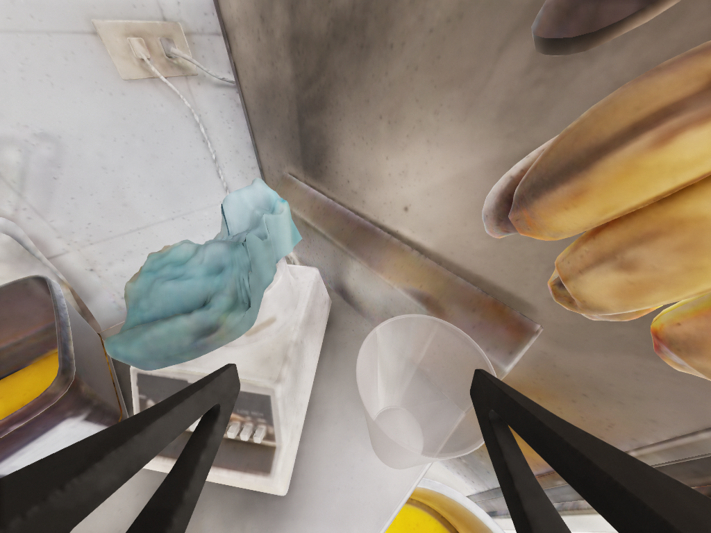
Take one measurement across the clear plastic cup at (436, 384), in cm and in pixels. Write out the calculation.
Actual span ≈ 9.0 cm
Opposite edges: (361, 401), (494, 371)
Span in the image = √((494 - 361)² + (401 - 371)²) = 136 px
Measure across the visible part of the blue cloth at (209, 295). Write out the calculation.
Actual span ≈ 9.1 cm
Opposite edges: (172, 245), (240, 336)
Span in the image = √((240 - 172)² + (336 - 245)²) = 114 px
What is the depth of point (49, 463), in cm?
4.9
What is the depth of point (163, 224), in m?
0.538
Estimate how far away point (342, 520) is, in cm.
22.6
